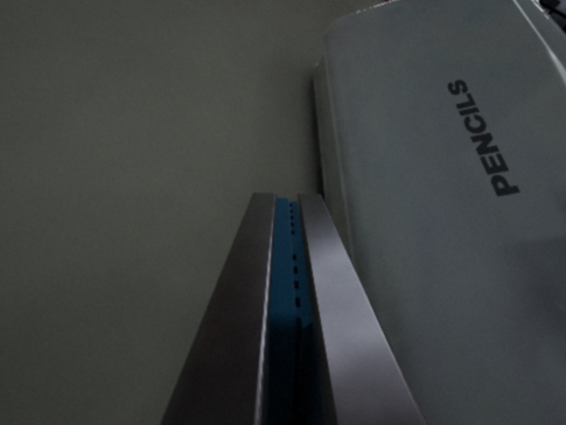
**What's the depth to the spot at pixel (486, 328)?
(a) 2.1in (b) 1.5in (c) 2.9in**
(c)

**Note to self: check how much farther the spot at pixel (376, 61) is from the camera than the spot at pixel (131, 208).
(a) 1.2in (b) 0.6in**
(a)

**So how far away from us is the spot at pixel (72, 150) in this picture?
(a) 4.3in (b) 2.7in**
(a)

